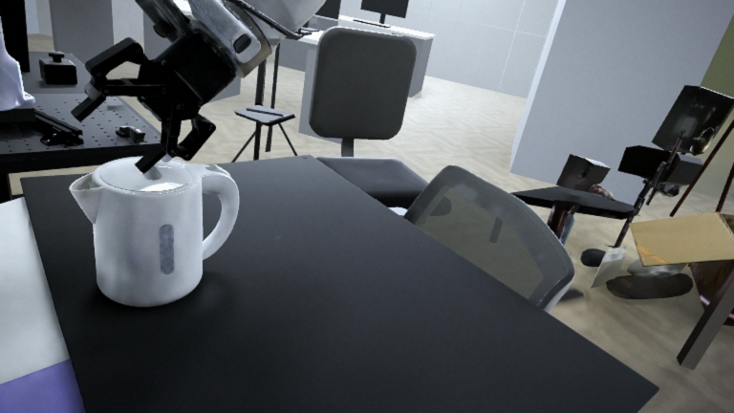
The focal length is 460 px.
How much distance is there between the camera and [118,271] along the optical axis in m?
0.560

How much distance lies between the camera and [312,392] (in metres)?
0.514

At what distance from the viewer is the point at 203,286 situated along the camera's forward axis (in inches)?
25.47

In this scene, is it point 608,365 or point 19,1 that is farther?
point 19,1

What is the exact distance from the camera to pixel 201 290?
639 millimetres

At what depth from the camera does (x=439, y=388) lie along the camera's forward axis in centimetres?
55.0

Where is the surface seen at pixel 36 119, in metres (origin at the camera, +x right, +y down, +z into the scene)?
(-0.688, -0.182, 0.968)

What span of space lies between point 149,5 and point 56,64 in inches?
40.06

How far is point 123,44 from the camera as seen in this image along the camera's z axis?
49.9 cm

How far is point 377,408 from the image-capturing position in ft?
1.671

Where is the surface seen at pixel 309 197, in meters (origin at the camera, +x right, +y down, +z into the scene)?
(-0.121, -0.019, 0.973)

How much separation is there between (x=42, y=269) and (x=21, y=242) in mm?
84

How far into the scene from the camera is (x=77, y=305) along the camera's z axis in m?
0.572

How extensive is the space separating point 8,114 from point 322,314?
2.574ft

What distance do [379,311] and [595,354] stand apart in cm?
31.1

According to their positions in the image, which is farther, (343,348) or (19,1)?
(19,1)

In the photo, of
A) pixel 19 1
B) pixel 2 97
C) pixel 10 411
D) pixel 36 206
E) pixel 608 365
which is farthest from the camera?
pixel 19 1
